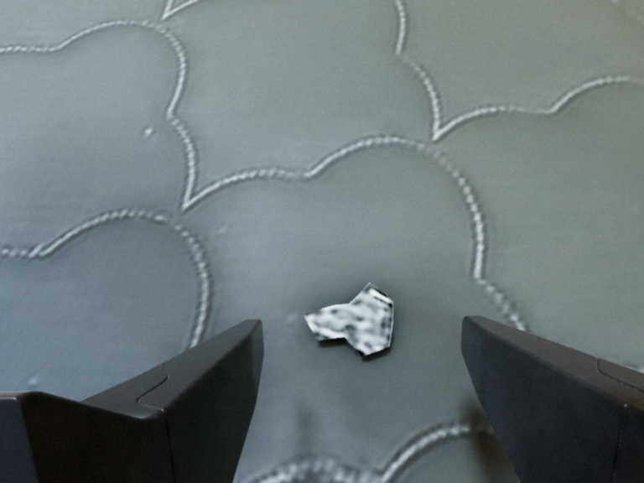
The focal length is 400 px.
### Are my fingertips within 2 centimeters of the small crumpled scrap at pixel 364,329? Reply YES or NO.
NO

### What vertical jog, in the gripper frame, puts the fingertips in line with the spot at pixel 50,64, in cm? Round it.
9 centimeters up

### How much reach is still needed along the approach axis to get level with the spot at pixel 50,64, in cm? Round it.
12 centimeters

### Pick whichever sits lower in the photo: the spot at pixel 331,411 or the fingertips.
the spot at pixel 331,411

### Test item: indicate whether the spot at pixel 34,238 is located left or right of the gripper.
left

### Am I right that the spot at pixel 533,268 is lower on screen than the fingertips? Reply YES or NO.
NO

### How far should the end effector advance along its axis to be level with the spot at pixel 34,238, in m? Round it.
0.07 meters

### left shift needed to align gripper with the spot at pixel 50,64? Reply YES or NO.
YES

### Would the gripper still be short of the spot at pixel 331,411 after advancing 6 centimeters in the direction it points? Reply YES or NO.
NO

